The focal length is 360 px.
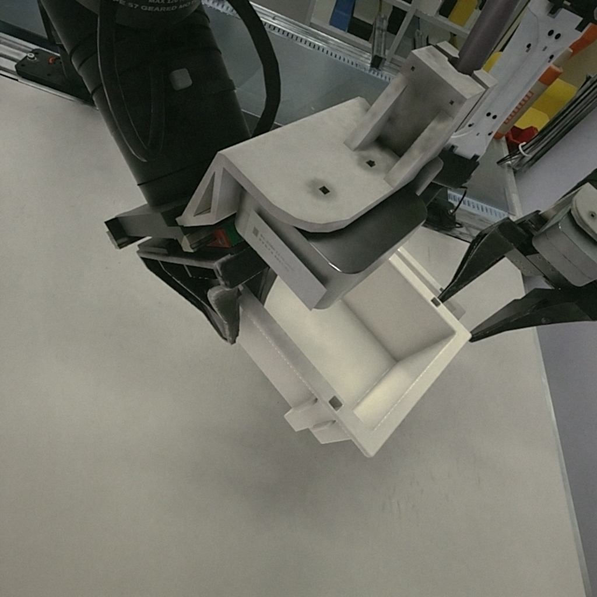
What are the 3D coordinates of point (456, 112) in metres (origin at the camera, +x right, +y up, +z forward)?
(0.039, 0.046, 0.088)

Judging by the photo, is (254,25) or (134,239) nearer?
(254,25)

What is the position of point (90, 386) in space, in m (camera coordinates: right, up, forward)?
(-0.230, -0.098, 0.398)

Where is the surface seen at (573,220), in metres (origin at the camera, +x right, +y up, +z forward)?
(0.163, 0.046, 0.213)

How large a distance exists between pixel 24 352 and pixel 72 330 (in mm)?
50

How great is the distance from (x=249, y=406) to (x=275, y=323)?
0.850ft

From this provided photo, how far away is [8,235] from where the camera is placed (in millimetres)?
448

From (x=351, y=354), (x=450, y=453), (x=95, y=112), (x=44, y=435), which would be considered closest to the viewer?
(x=351, y=354)

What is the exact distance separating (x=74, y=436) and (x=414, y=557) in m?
0.40

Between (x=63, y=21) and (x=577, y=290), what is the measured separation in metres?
0.34

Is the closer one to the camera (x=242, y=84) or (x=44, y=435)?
(x=44, y=435)

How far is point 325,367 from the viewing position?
0.961 ft

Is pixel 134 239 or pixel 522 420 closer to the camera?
pixel 134 239

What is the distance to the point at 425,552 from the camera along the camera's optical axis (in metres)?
0.42

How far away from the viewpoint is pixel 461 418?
0.52 m

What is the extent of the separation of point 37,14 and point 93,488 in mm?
810

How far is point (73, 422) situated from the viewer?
1.239 ft

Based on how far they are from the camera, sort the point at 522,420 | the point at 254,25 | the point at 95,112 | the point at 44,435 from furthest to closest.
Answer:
the point at 95,112, the point at 522,420, the point at 44,435, the point at 254,25

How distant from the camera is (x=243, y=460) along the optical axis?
408 millimetres

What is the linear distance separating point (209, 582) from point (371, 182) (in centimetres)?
41.3

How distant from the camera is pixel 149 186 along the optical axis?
151mm

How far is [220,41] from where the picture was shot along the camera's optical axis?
779 mm

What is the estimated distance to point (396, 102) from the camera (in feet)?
0.31
